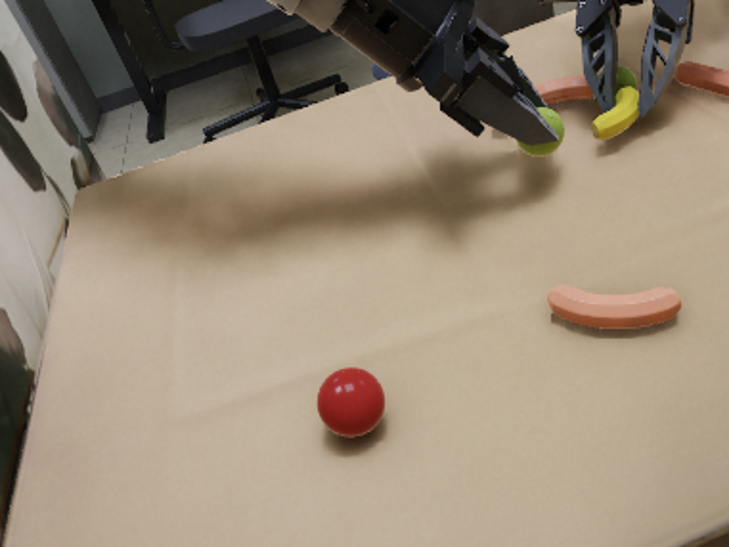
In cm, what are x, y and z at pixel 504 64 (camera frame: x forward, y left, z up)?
(47.6, -9.7, 14.6)

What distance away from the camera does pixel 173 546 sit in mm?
324

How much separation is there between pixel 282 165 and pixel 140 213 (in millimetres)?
137

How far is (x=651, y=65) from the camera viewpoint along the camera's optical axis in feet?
1.60

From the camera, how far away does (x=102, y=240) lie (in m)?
0.62

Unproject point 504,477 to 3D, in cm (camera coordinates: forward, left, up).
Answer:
(30.1, -6.2, -9.1)

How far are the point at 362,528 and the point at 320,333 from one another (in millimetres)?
146

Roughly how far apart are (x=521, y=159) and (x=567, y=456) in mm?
285

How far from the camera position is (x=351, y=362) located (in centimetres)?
39.3

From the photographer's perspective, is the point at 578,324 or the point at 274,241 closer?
the point at 578,324

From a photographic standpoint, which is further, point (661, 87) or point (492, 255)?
point (661, 87)

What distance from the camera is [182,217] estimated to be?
612 mm

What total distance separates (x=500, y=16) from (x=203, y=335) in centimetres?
56.8

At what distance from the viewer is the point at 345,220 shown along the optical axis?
526 mm

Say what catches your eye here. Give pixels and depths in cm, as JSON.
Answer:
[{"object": "pink curved stick", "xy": [628, 305], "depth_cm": 34.2}, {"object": "yellow curved stick", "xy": [622, 113], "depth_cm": 48.8}, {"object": "red ball", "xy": [343, 402], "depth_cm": 32.5}]

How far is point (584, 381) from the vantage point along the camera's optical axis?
332 mm

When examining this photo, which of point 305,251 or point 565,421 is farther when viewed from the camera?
point 305,251

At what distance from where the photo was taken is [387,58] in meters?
0.43
